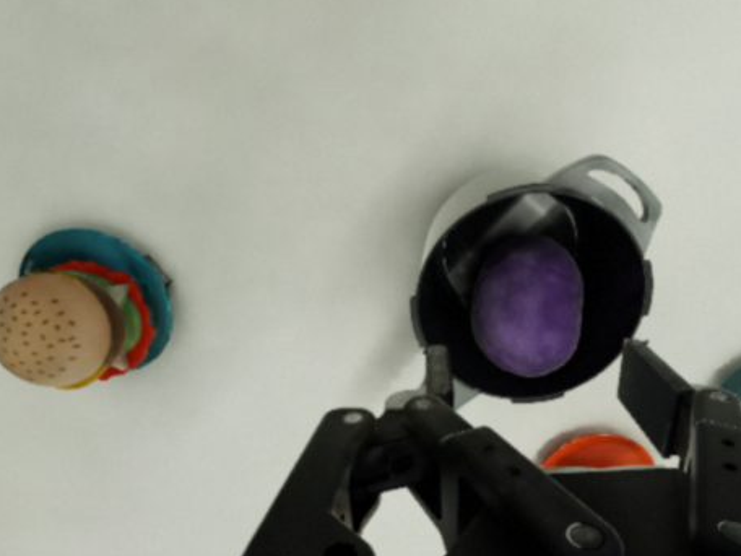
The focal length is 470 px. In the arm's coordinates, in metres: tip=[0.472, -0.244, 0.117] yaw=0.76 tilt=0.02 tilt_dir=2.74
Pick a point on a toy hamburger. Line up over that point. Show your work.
Toy hamburger: at (78, 311)
Going straight down, the gripper lands at: (505, 309)
Gap right in the image ≈ -0.235 m
Gap up in the image ≈ -0.003 m
Image right, in the arm's axes = (cos(yaw), sin(yaw)) = (cos(0.76), sin(0.76)) = (0.725, 0.689)
Image up, in the arm's axes = (-sin(yaw), cos(yaw)) = (-0.689, 0.725)
Move = gap right · image right + gap up · image up = -0.235 · (0.725, 0.689) + (-0.003) · (-0.689, 0.725) = (-0.168, -0.164) m
Goal = tip + move = (0.472, -0.244) + (-0.168, -0.164) = (0.304, -0.408) m
Length of the move = √((-0.168)² + (-0.164)²) = 0.235 m
Lined up before moving (within 0.02 m)? 0.235 ≥ 0.02, so no
